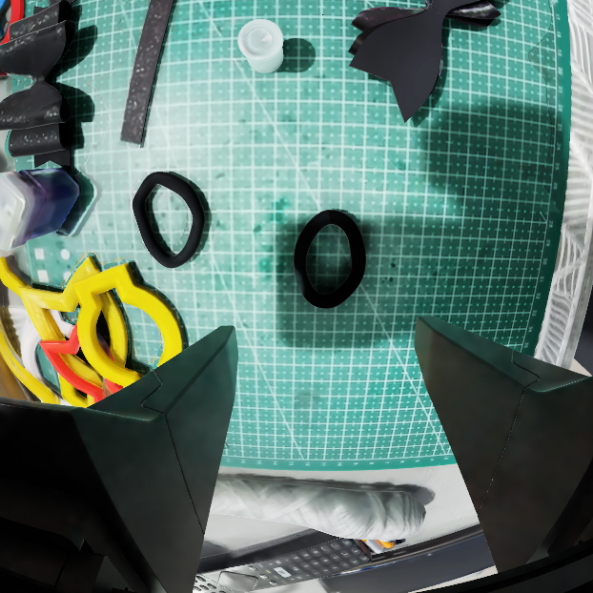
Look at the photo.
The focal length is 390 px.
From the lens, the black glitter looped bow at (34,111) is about 14 cm away.
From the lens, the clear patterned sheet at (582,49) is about 14 cm away.
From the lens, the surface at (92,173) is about 17 cm away.
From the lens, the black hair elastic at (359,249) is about 18 cm away.
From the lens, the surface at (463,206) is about 17 cm away.
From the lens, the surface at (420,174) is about 17 cm away.
